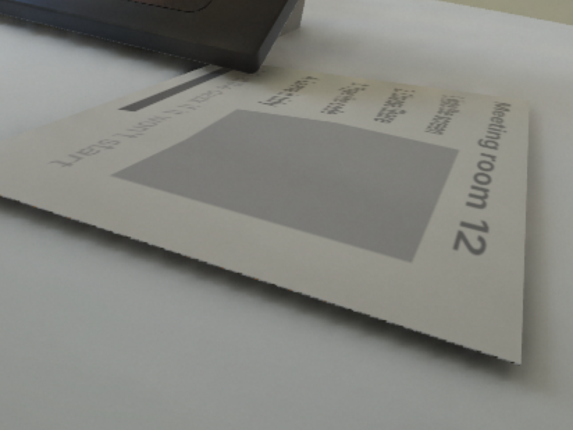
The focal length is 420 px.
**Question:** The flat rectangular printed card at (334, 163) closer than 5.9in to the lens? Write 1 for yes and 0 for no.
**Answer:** 1

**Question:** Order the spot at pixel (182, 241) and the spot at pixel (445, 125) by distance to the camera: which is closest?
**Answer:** The spot at pixel (182, 241).

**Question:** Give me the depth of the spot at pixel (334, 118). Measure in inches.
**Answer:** 5.5in.

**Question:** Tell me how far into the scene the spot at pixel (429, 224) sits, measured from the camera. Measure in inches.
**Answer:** 3.8in.

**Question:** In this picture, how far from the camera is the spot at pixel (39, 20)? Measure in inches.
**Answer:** 7.0in.

